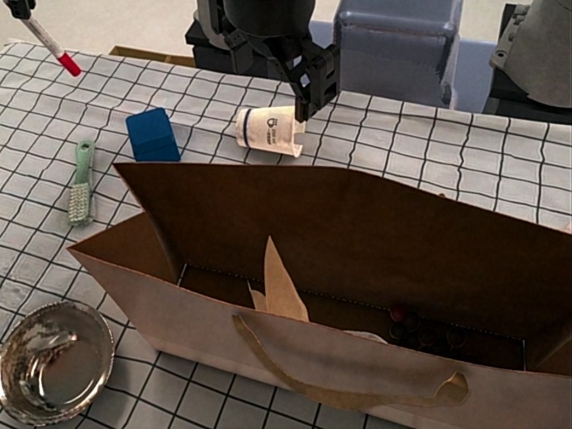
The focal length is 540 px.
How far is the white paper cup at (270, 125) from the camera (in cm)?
76.6
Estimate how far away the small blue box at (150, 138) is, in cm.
74.9
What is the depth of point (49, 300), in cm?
68.7
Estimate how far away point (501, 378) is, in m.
0.350
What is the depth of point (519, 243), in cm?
40.5
